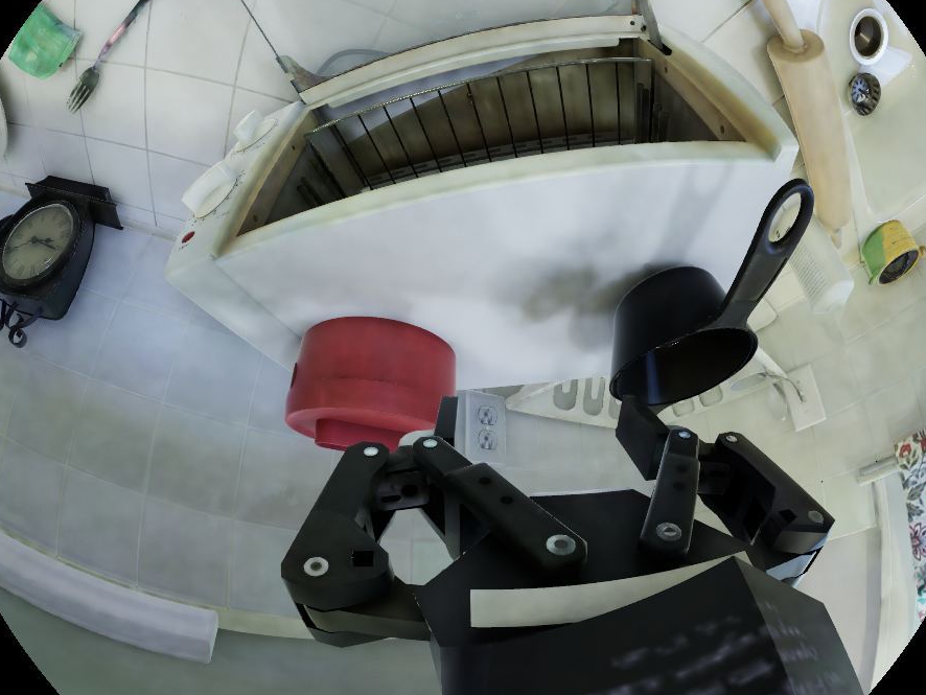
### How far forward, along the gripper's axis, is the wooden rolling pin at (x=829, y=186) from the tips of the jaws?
13.2 centimeters forward.

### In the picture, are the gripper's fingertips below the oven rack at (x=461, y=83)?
Yes.

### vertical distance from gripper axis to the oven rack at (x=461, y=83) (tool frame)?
I'd say 18.3 centimeters up.

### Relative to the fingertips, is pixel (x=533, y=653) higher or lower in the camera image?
Pixel (x=533, y=653) is lower in the camera image.

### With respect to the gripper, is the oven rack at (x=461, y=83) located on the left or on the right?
Easy: left.

